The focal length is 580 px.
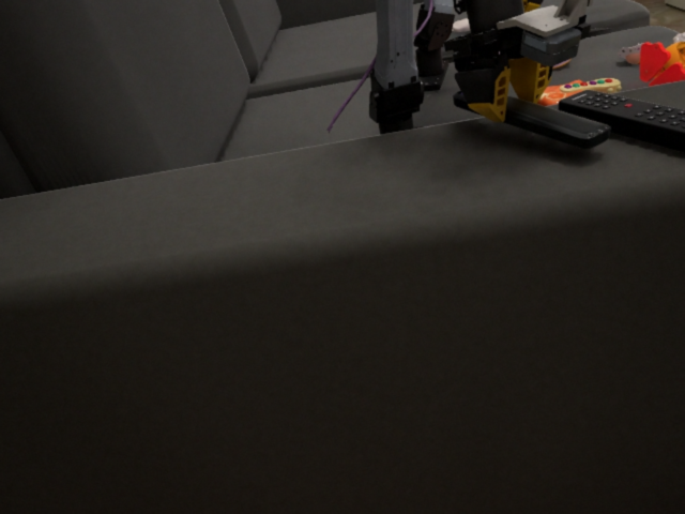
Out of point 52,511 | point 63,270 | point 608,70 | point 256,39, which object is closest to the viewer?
point 63,270

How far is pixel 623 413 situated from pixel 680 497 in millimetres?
188

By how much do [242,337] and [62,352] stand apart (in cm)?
19.3

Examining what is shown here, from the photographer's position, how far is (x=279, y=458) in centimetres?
70.0

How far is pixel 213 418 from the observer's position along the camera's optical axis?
2.173 feet

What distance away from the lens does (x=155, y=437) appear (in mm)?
680

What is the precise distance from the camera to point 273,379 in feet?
2.067

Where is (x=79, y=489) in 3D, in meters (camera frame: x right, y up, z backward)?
(-0.333, -0.295, -0.732)

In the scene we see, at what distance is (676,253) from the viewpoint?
542 millimetres

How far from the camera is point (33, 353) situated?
2.003 ft

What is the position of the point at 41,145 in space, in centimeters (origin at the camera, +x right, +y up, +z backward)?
(-41.0, 15.2, -78.5)

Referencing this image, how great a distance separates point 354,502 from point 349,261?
1.214ft

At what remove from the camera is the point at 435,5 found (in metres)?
1.329

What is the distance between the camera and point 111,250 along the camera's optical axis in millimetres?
603

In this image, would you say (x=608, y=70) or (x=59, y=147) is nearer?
(x=59, y=147)

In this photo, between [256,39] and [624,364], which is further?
[256,39]

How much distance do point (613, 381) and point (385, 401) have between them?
0.818 feet
